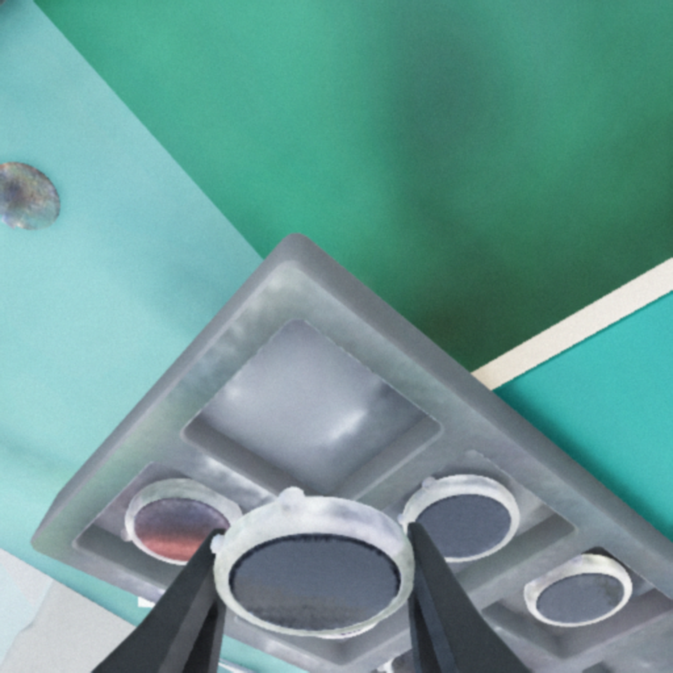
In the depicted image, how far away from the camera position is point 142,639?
8.7 centimetres

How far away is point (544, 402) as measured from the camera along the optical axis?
19.4 centimetres

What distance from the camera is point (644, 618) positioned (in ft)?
0.755

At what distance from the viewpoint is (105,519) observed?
8.16 inches

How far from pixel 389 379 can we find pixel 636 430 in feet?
0.375

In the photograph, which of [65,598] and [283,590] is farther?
[65,598]

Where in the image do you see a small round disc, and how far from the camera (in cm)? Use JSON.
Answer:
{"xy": [28, 197], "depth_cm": 28.5}

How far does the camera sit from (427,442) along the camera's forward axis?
0.171 metres

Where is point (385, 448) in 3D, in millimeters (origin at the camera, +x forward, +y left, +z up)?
(188, -18, -41)

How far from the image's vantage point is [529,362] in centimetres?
19.1

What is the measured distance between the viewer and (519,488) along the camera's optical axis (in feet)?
0.655

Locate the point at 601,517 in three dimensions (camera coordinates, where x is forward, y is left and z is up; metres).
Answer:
(0.190, -0.099, -0.068)

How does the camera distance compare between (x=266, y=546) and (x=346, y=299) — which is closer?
(x=266, y=546)

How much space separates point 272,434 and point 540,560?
0.392 ft

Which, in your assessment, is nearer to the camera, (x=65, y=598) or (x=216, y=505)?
(x=216, y=505)

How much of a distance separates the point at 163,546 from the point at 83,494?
40 millimetres

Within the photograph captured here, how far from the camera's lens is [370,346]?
0.151 metres

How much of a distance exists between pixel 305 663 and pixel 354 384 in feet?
0.515
